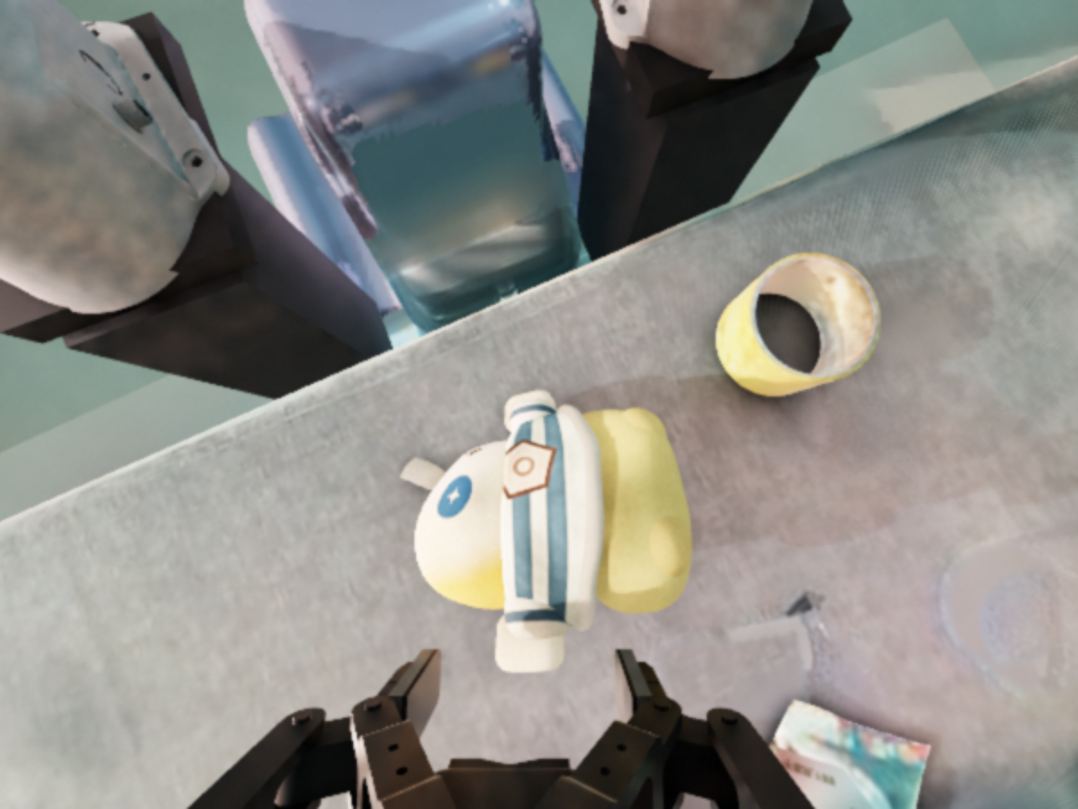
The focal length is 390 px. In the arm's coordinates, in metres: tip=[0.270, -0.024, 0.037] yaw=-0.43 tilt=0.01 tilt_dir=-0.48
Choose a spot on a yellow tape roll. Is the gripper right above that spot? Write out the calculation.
Yellow tape roll: pixel (833, 291)
Going straight down, the gripper lands at: (530, 647)
Offset right in the picture ~ 0.207 m
Offset up in the picture ~ 0.208 m
Picture right, in the arm's axes = (cos(yaw), sin(yaw)) = (cos(-0.43), sin(-0.43)) = (0.909, -0.417)
Picture up, in the arm's axes = (-sin(yaw), cos(yaw)) = (0.417, 0.909)
Move = offset right * picture right + offset up * picture up = 0.207 * (0.909, -0.417) + 0.208 * (0.417, 0.909) = (0.275, 0.103) m
New position = tip + move = (0.270, -0.024) + (0.275, 0.103) = (0.545, 0.079) m
Distance to move = sqrt(0.275**2 + 0.103**2) = 0.294 m
Lined up (within 0.02 m)? 0.294 >= 0.02, so no
